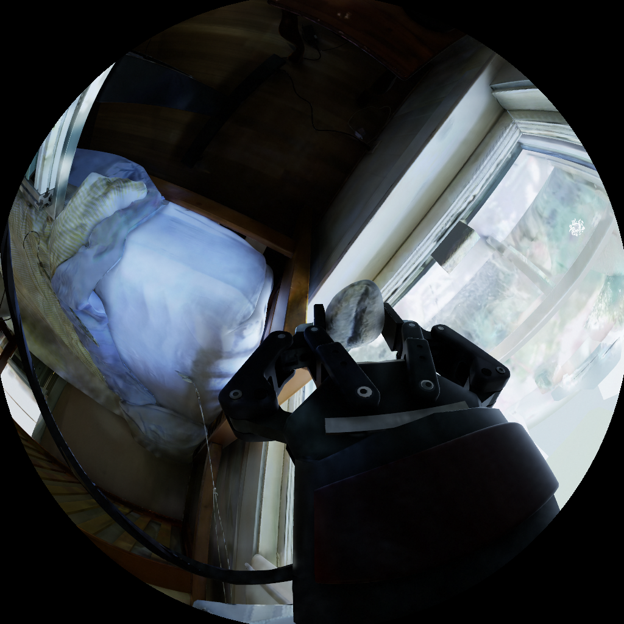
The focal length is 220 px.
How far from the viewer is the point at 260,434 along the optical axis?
7.8 centimetres

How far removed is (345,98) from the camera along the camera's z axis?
2.014 feet

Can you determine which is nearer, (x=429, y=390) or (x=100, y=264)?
(x=429, y=390)

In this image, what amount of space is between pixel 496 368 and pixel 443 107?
58.0cm

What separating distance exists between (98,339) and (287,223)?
934 mm

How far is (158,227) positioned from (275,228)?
718mm

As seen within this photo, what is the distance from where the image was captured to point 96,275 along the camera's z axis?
10.00 inches

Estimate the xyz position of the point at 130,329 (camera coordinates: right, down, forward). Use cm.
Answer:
(-44.4, 4.4, 40.7)

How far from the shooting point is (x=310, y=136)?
29.25 inches

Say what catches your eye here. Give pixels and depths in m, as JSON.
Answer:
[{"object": "rumpled bedding", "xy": [160, 431], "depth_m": 0.670}]

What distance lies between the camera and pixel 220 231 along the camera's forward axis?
50.5 cm

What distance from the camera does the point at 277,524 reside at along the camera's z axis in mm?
327

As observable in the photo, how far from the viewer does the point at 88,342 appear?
34.8cm

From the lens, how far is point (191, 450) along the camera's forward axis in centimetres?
77.2

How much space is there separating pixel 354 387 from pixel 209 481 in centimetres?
72.8

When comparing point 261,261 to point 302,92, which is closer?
point 261,261

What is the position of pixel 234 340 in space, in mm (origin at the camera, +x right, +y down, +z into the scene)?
(-156, 57, 420)
